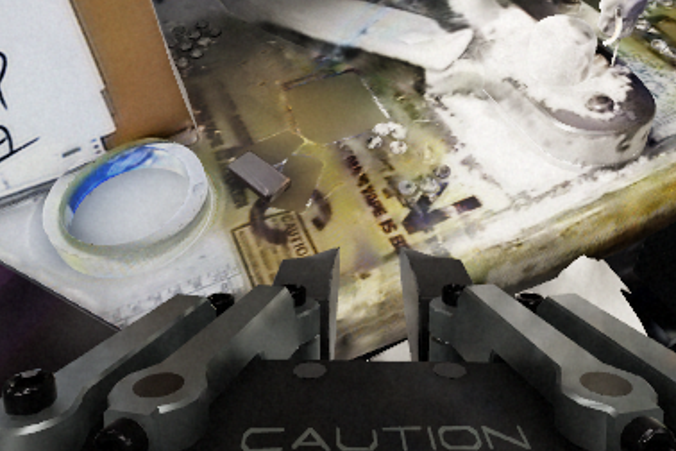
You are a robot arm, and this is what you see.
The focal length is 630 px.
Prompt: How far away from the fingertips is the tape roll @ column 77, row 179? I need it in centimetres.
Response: 24.5 centimetres

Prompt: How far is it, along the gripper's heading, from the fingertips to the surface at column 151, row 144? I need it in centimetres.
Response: 19.5 centimetres

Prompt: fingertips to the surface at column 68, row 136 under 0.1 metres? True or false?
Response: false

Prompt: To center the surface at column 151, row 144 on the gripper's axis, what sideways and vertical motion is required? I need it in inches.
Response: left by 5.1 inches / up by 0.4 inches

